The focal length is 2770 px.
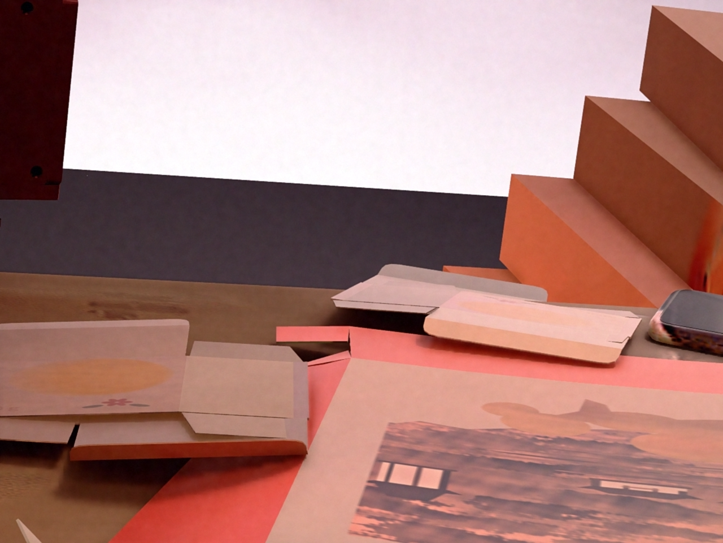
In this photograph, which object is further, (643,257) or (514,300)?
(643,257)

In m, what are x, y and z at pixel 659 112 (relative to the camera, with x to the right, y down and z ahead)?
(0.243, -0.129, 2.259)

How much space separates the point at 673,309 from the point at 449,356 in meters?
0.189

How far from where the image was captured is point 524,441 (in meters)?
0.999

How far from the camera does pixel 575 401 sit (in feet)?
3.467

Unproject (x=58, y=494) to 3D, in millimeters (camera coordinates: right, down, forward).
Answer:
(-104, 76, 948)

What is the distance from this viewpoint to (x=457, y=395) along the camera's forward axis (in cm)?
105.3

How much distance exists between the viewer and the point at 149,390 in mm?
1025

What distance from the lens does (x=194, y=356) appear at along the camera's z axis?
1078mm

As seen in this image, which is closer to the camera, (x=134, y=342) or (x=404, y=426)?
(x=404, y=426)

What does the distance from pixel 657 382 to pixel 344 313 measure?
0.187 metres

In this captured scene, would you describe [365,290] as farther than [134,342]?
Yes

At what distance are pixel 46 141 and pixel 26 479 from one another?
122mm

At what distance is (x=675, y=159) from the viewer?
6.789ft

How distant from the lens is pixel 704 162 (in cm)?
207.2

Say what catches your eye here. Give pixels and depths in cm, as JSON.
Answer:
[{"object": "black phone", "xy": [704, 327], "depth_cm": 124.7}, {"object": "small flattened box", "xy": [213, 401], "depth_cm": 101.1}, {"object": "small beige box", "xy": [568, 337], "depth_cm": 114.2}]

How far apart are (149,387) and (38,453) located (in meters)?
0.060

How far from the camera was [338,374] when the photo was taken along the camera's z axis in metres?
1.070
